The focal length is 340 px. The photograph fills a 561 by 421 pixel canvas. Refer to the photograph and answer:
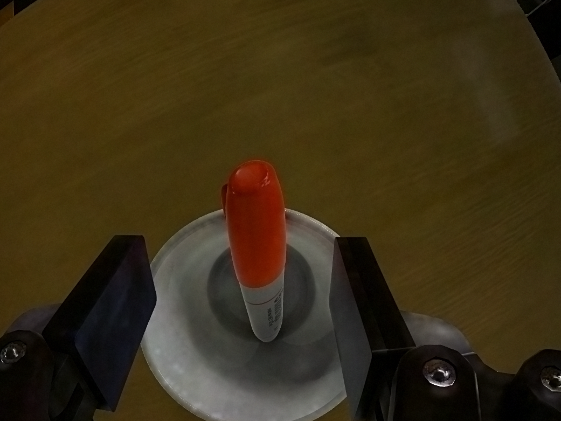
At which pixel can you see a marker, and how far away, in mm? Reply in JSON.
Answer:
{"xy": [269, 316], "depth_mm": 154}

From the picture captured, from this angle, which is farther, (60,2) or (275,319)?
(60,2)

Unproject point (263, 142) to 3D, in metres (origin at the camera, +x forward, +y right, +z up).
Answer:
(0.214, -0.011, 0.044)

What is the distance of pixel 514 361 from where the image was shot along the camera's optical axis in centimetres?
21.6

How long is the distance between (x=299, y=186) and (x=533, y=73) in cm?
23.6

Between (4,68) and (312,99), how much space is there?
270mm

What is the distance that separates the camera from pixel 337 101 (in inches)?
8.51

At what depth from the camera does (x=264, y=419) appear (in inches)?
4.90

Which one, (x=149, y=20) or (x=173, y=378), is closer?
(x=173, y=378)

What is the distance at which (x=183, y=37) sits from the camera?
214 mm

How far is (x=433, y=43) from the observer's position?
0.722 ft

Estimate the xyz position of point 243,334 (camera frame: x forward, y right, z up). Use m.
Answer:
(0.197, -0.023, -0.076)

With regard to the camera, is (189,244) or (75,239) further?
(75,239)

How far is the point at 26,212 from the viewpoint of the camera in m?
0.207

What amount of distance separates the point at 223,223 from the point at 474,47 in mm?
245

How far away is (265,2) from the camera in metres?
0.217

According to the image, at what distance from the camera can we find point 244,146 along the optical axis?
0.214m

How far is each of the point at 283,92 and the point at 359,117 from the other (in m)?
0.053
